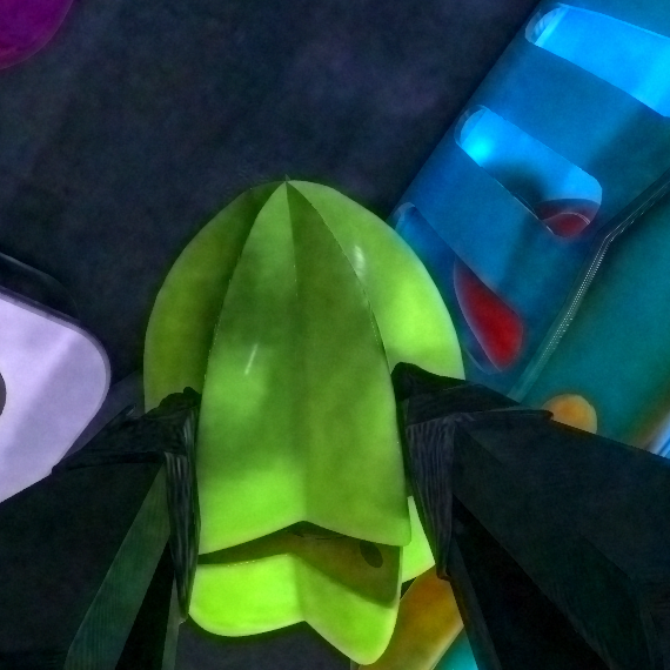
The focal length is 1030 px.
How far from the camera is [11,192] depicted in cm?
23.5

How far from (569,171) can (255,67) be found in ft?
0.36

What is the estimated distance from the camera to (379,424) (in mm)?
134

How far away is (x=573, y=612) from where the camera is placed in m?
0.09

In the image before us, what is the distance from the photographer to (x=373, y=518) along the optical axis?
0.14 metres

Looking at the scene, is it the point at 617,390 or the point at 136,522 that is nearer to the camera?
the point at 136,522

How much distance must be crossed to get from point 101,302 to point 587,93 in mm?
129

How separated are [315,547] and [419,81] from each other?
0.514ft

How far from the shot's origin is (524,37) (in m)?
0.26

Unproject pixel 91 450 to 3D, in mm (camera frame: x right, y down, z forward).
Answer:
(-28, 13, 119)

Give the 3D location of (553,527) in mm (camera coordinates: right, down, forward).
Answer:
(19, 17, 89)

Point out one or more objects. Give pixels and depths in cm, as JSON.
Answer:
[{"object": "green pointed toy", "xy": [255, 292], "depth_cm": 13.0}]

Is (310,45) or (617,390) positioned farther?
(310,45)

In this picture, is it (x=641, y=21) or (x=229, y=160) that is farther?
(x=229, y=160)

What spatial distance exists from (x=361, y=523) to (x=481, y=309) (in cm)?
14.6

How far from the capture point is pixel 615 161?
0.688 feet

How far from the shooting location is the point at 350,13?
249mm

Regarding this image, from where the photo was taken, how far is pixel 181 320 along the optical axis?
0.482 ft
